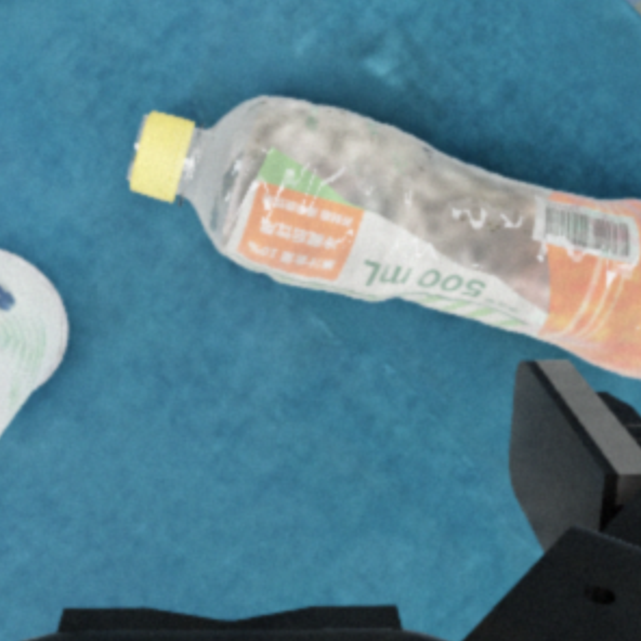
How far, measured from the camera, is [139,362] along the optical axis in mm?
414

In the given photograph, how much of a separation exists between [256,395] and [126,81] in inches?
5.68

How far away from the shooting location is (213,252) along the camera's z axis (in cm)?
39.8

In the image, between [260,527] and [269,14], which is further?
[260,527]

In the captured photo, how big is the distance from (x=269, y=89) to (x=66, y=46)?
0.262ft

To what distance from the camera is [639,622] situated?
0.08 metres

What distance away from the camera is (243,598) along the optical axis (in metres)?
0.46

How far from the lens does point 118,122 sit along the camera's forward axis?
37.4cm

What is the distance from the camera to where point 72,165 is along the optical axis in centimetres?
38.0

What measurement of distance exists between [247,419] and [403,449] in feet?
0.23

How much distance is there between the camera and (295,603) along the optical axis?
18.33 inches

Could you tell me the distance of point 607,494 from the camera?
0.383ft

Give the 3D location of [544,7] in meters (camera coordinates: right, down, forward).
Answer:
(0.085, -0.119, 0.370)

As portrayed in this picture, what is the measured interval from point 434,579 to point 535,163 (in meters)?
0.20

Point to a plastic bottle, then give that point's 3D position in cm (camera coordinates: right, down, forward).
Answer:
(254, 198), at (-2.2, -4.1, 32.2)

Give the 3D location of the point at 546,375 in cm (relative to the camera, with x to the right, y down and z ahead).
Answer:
(3.2, 0.8, 14.2)
